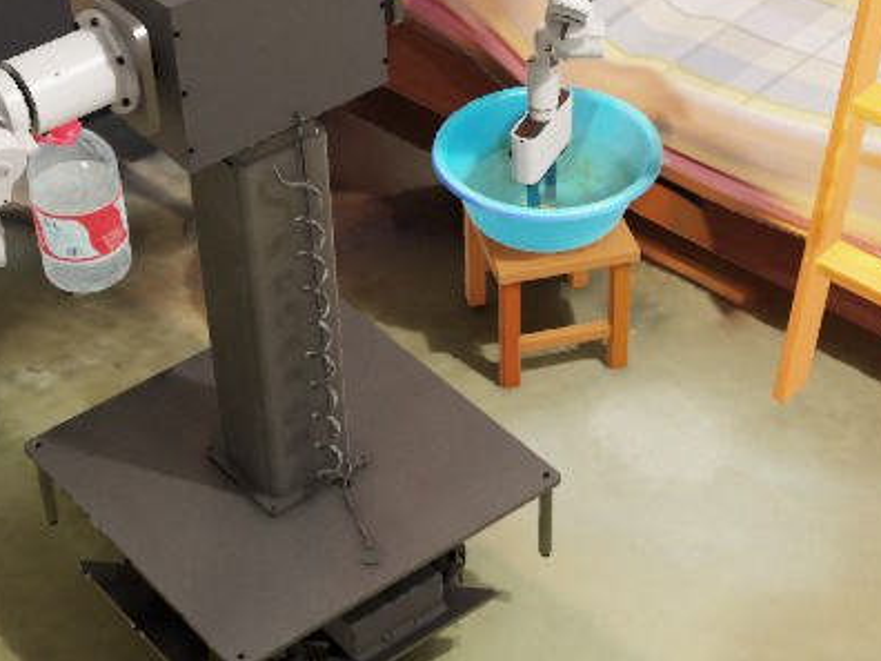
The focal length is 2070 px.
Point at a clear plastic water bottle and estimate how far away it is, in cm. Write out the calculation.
Position in the image: (92, 194)
Opposite edges: (33, 216), (124, 200)
Apparent size = sqrt((124 - 33)^2 + (216 - 200)^2) = 92 px
Actual size ≈ 16.5 cm
Depth = focal length * actual size / apparent size = 2070 * 16.5 / 92 = 371.2 cm
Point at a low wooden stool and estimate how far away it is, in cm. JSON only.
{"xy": [519, 268], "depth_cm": 336.8}
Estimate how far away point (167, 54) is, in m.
2.40
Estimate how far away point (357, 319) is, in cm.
325.1
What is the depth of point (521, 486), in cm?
293.8
